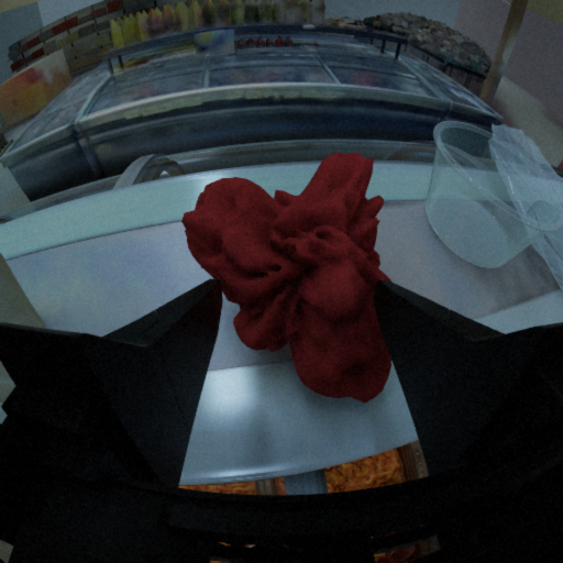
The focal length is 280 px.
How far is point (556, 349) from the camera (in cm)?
3.7
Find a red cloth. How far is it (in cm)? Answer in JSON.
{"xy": [254, 240], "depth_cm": 12.1}
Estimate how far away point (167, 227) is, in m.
0.228
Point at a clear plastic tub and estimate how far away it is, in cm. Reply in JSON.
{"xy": [477, 219], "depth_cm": 17.6}
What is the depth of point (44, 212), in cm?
24.5
